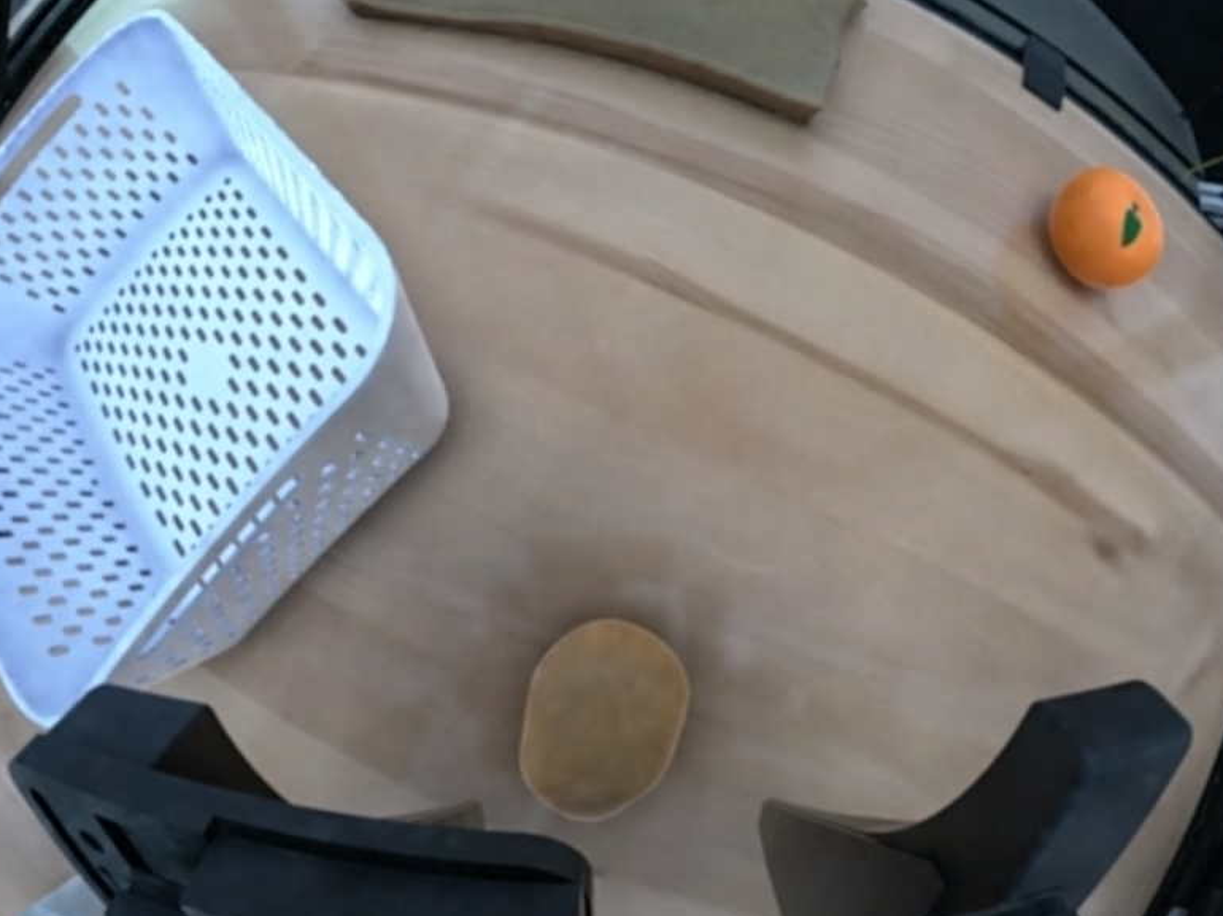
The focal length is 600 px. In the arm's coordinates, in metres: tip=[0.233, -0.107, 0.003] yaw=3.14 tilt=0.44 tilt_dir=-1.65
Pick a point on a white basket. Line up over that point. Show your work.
White basket: pixel (18, 327)
Going straight down, the gripper lands at: (621, 809)
Gap right in the image ≈ -0.253 m
Gap up in the image ≈ 0.159 m
Image right, in the arm's axes = (cos(yaw), sin(yaw)) = (cos(3.14), sin(3.14)) = (-1.000, 0.002)
Image up, in the arm's axes = (-sin(yaw), cos(yaw)) = (-0.002, -1.000)
Move = gap right * image right + gap up * image up = -0.253 * (-1.000, 0.002) + 0.159 * (-0.002, -1.000) = (0.253, -0.160) m
Goal = tip + move = (0.233, -0.107) + (0.253, -0.160) = (0.486, -0.267) m
Length of the move = sqrt(0.253^2 + (-0.160)^2) = 0.299 m
Lined up already (within 0.02 m)? 0.299 >= 0.02, so no
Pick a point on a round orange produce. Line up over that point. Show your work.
Round orange produce: pixel (1115, 250)
Going straight down, the gripper lands at: (621, 809)
Gap right in the image ≈ 0.193 m
Gap up in the image ≈ 0.181 m
Image right, in the arm's axes = (cos(yaw), sin(yaw)) = (cos(3.14), sin(3.14)) = (-1.000, 0.002)
Image up, in the arm's axes = (-sin(yaw), cos(yaw)) = (-0.002, -1.000)
Move = gap right * image right + gap up * image up = 0.193 * (-1.000, 0.002) + 0.181 * (-0.002, -1.000) = (-0.193, -0.181) m
Goal = tip + move = (0.233, -0.107) + (-0.193, -0.181) = (0.040, -0.288) m
Length of the move = sqrt((-0.193)^2 + (-0.181)^2) = 0.265 m
Lined up already (within 0.02 m)? 0.265 >= 0.02, so no
